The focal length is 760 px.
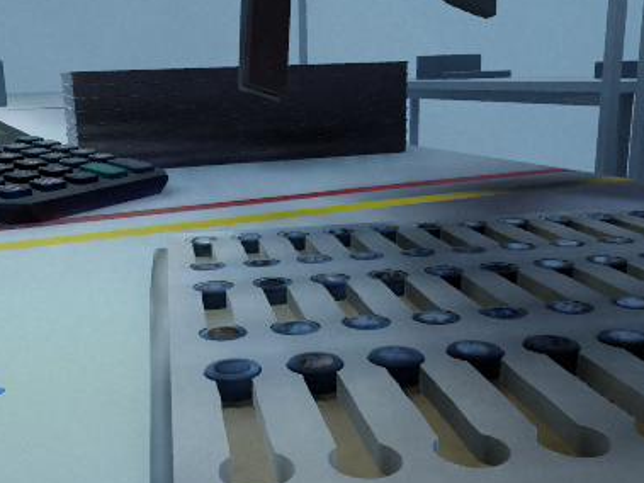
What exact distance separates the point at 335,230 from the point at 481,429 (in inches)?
5.93

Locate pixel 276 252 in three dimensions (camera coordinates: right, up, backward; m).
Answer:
(-0.014, -0.003, -0.232)

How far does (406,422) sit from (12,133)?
1.275 ft

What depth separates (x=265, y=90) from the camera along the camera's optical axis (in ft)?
1.01

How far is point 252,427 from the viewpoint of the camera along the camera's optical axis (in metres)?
0.13

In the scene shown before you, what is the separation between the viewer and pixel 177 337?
0.517 feet

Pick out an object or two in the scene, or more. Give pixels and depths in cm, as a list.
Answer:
- dark blue peg (235, 385): 13.4 cm

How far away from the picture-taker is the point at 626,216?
277 mm

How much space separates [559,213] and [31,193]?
218mm

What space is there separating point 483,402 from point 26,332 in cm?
11.4

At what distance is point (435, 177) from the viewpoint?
1.408 ft

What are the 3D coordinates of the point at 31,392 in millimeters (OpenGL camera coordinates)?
(-58, -30, -146)

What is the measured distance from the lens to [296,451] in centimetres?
10.9

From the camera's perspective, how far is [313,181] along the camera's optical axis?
426mm

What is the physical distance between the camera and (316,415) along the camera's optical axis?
12.1 cm

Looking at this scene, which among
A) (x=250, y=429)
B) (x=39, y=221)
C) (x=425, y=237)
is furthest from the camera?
(x=39, y=221)

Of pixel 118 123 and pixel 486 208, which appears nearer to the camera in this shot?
pixel 486 208
